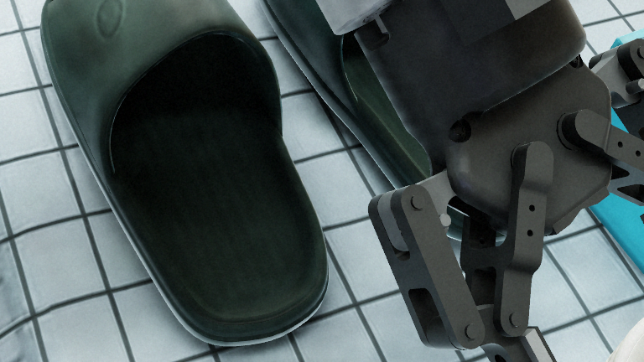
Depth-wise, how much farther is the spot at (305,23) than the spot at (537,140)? 18.4 centimetres.
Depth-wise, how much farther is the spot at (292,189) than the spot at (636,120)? 9.2 centimetres.
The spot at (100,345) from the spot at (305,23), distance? 21.3 centimetres.
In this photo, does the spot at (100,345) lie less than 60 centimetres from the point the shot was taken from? Yes.
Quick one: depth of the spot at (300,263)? 44.3 centimetres.
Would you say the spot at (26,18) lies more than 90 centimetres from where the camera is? No.
